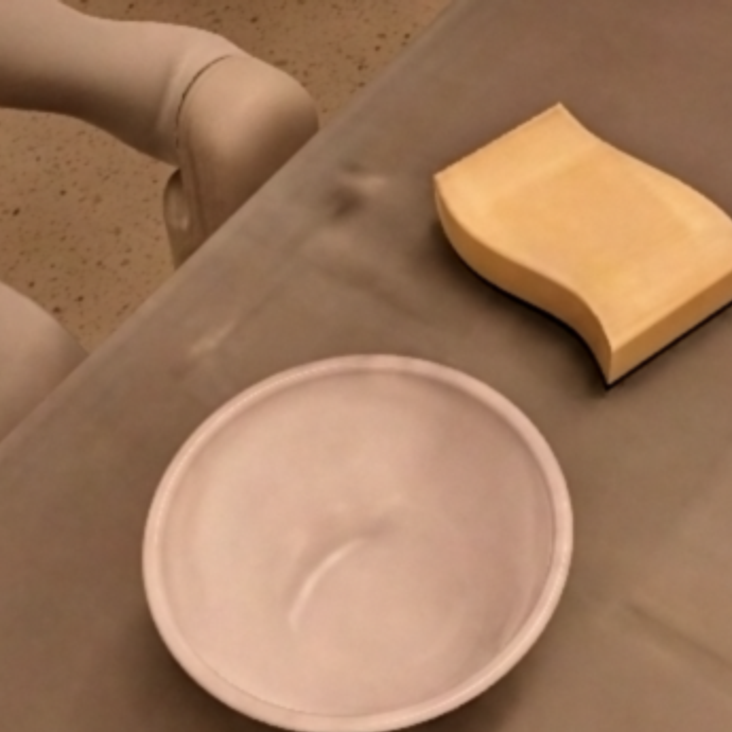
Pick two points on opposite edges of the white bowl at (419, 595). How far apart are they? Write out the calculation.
True span ≈ 12.9 cm
Opposite edges: (142, 545), (572, 545)
Span in the image = 572 - 142 = 430 px
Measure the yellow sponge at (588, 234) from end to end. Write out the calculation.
True span ≈ 11.7 cm
Opposite edges: (486, 146), (697, 328)
Span in the image = sqrt((697 - 486)^2 + (328 - 146)^2) = 279 px
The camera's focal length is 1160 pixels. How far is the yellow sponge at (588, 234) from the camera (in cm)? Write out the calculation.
Depth = focal length * true span / span in the image = 1160 * 11.7 / 279 = 48.6 cm
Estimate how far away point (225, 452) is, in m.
0.382
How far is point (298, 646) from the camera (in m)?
0.393
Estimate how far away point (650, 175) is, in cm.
46.0
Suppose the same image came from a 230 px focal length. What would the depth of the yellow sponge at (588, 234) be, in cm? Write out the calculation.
Depth = focal length * true span / span in the image = 230 * 11.7 / 279 = 9.6 cm
